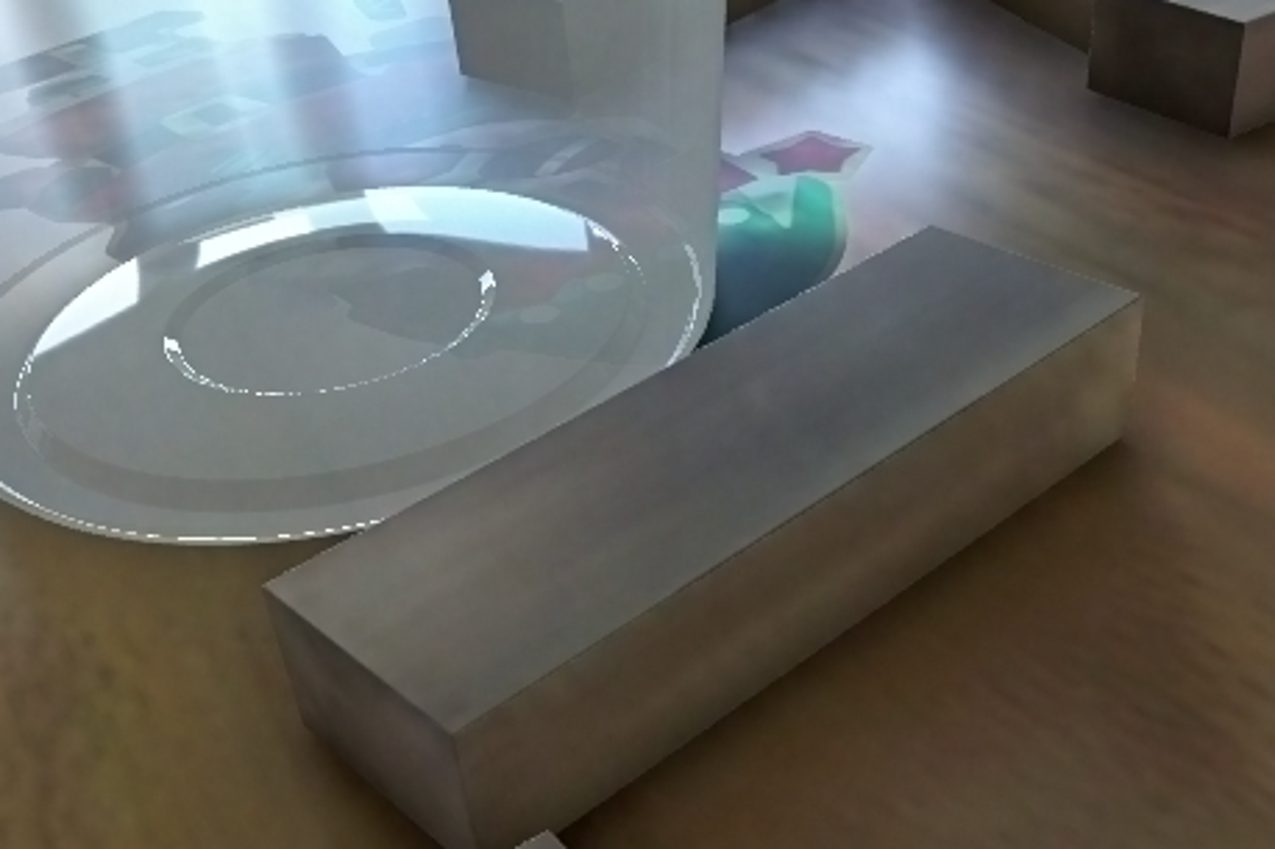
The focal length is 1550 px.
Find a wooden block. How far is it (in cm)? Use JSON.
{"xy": [547, 627], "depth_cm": 10.7}
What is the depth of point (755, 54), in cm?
23.4
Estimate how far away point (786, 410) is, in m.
0.126
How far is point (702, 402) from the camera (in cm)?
12.9
